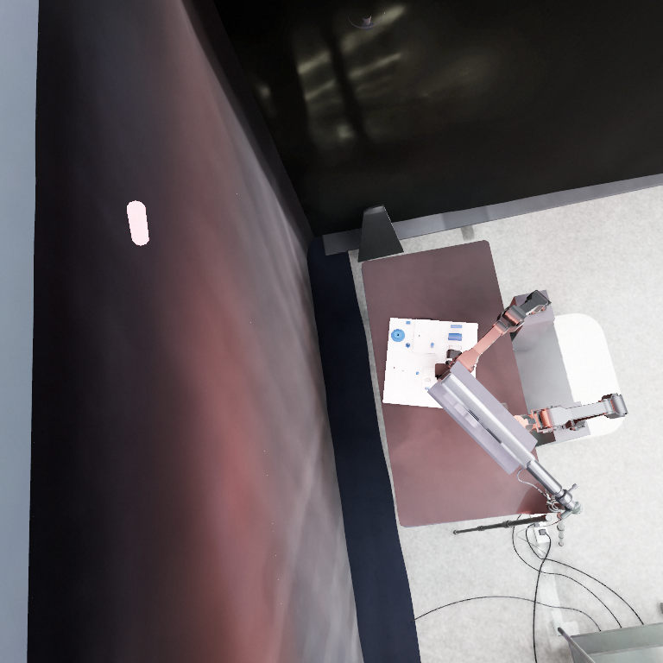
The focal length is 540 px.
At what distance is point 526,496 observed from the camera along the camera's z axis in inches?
85.25

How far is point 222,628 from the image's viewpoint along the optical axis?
1.118m

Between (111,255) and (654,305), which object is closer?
(111,255)

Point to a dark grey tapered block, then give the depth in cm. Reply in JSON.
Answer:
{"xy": [384, 244], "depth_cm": 335.9}

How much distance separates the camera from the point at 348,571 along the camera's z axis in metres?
2.897

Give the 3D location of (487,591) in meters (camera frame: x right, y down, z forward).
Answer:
(0.825, 1.378, 2.862)

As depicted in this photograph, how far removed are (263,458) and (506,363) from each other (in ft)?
3.875

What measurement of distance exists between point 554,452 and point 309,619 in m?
1.754

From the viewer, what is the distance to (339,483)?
3.114 meters

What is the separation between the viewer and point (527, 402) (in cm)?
279.7

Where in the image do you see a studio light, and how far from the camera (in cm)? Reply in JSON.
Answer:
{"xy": [469, 413], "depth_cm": 169.4}

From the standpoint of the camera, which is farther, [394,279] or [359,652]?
[359,652]

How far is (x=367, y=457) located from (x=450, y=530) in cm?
59.8

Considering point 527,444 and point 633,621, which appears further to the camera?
point 633,621

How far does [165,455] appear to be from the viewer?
0.995 m

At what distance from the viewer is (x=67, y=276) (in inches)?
31.51

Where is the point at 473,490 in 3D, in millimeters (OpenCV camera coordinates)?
(579, 649, 2202)

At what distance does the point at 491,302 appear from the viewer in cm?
239.5

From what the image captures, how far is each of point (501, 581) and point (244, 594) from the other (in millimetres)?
2050
